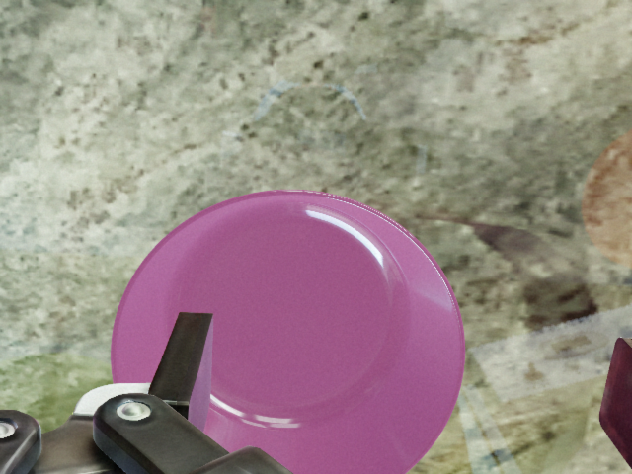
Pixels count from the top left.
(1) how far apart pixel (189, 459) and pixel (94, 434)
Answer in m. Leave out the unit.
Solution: 0.02
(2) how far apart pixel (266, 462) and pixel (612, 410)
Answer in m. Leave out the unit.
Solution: 0.10
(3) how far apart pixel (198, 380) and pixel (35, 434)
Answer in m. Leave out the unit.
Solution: 0.03
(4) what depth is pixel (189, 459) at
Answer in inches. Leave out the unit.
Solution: 4
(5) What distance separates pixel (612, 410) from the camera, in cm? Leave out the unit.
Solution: 16
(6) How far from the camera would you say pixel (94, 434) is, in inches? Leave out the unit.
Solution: 4
